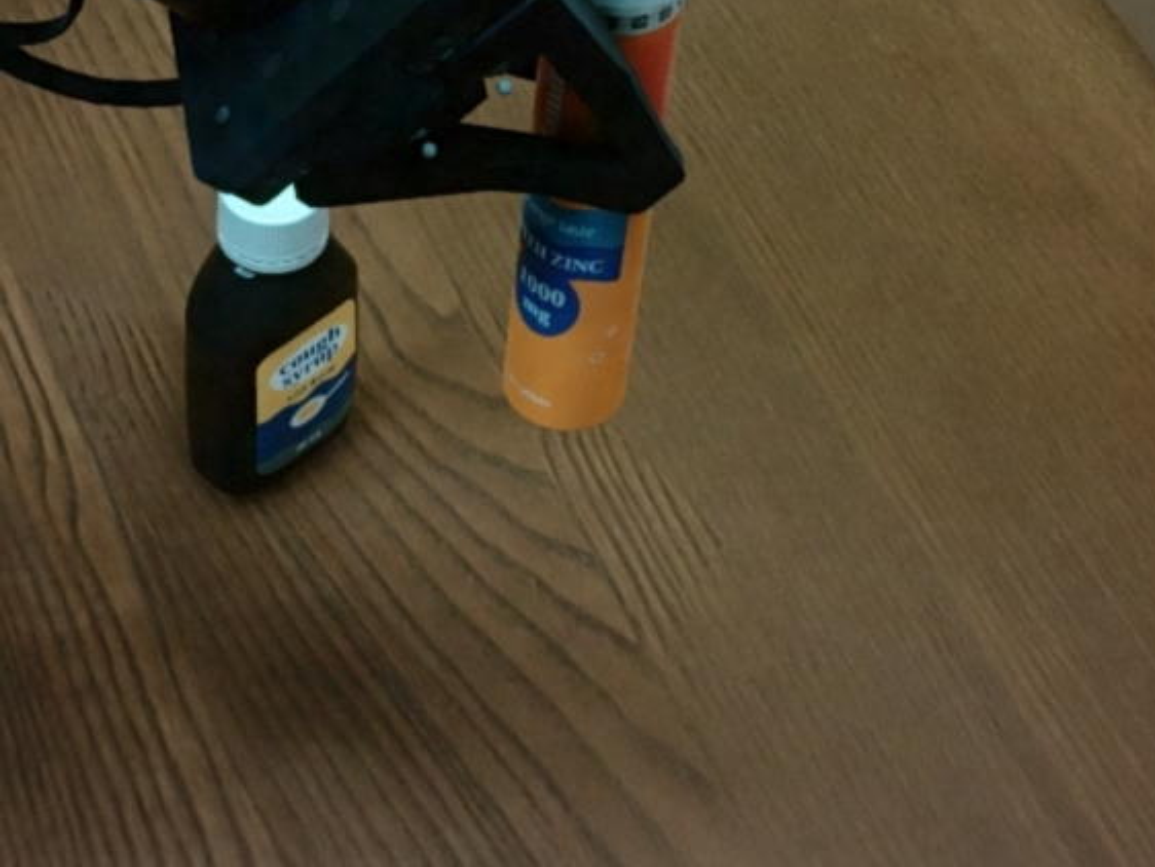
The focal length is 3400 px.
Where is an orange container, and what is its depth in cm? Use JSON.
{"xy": [557, 377], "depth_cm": 73.9}
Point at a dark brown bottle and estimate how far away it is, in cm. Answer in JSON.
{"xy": [274, 352], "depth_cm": 92.5}
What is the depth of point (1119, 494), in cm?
100.1
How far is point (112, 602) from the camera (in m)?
0.943
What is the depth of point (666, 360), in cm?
101.9
